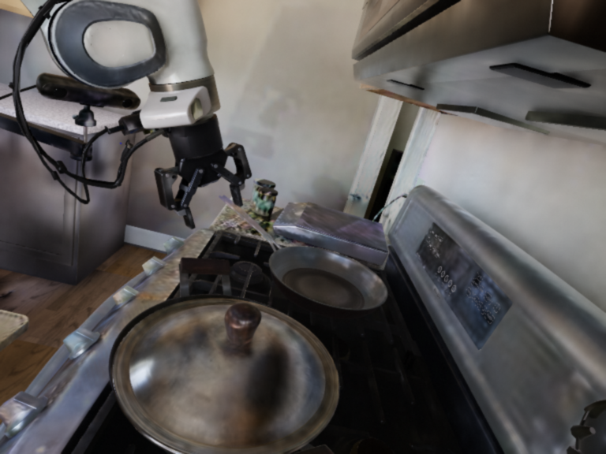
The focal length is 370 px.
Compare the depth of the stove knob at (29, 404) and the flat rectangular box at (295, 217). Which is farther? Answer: The flat rectangular box.
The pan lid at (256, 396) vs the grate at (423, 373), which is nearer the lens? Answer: The pan lid.
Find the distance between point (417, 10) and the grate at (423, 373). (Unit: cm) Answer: Around 56.9 centimeters.
